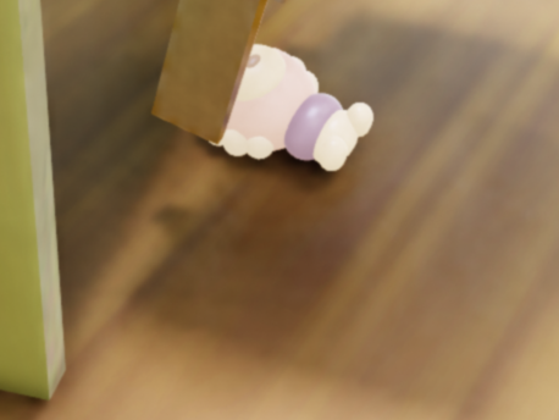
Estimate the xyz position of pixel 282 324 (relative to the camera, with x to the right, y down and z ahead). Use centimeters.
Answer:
(0.1, 2.3, 29.2)

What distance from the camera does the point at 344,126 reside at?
33.1cm

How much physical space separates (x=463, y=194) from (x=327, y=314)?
5.3 cm

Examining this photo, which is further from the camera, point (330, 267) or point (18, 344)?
point (330, 267)

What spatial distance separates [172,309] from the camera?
0.966 ft

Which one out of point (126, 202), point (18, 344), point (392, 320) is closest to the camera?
point (18, 344)

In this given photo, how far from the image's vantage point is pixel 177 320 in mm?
292

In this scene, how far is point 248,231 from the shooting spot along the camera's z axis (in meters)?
0.317

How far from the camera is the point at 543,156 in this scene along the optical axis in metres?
0.345

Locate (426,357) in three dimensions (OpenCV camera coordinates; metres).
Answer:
(0.028, 0.028, 0.286)

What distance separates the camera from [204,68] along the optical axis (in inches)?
11.53

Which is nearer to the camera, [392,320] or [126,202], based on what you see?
[392,320]

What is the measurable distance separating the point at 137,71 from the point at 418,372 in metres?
0.125

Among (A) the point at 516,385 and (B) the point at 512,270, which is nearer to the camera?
(A) the point at 516,385

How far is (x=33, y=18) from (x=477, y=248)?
123mm

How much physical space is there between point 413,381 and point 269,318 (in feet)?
0.106

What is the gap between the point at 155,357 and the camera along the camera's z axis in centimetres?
28.3

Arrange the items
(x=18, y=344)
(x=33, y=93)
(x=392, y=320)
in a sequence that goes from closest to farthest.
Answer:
1. (x=33, y=93)
2. (x=18, y=344)
3. (x=392, y=320)

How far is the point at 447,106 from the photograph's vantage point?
0.361 meters

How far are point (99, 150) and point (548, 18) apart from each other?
0.441ft

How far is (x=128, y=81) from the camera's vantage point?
1.198ft

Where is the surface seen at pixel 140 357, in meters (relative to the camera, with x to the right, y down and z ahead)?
(-0.026, 0.028, 0.283)
